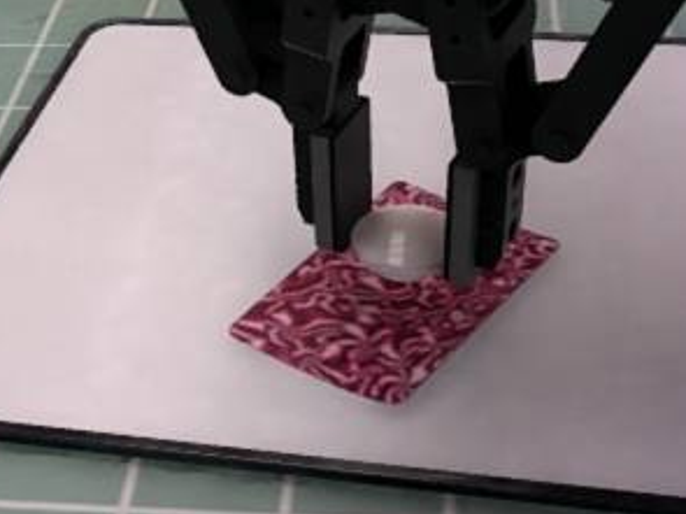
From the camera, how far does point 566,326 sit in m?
0.379

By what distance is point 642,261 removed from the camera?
1.316ft

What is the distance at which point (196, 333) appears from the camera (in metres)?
0.380

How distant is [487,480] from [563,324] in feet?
0.207

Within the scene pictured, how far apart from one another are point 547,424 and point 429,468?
0.108 feet

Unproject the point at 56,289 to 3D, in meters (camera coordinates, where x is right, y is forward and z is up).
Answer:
(-0.082, 0.397, -0.009)

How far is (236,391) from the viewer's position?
1.183 ft

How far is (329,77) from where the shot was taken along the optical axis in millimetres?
338

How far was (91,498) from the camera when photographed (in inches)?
13.23

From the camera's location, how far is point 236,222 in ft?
1.382

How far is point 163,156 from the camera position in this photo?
451 millimetres

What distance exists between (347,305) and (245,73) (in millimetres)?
74

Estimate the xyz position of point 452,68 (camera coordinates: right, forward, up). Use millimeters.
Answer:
(24, 317, 42)

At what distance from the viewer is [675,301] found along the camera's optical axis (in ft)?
1.269

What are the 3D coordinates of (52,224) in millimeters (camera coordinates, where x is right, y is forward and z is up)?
(-88, 423, 10)
